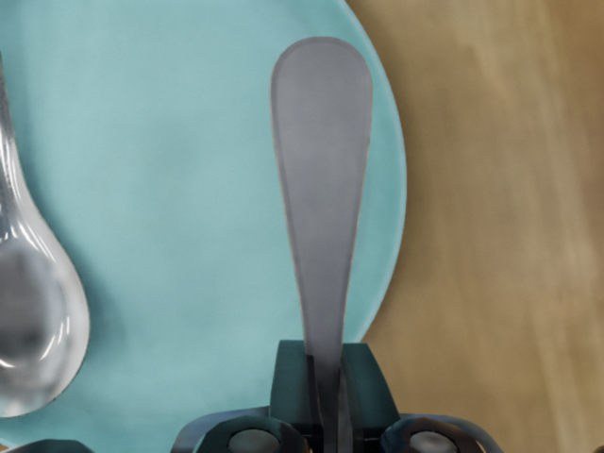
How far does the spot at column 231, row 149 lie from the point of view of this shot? 14.8 cm
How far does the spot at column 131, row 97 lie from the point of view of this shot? 14.6 cm
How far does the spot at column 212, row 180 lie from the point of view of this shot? 14.8 cm
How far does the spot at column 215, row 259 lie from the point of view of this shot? 15.1 cm
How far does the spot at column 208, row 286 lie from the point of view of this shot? 15.1 cm
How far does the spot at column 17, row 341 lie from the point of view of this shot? 14.0 cm
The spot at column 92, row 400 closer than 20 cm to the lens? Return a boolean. true
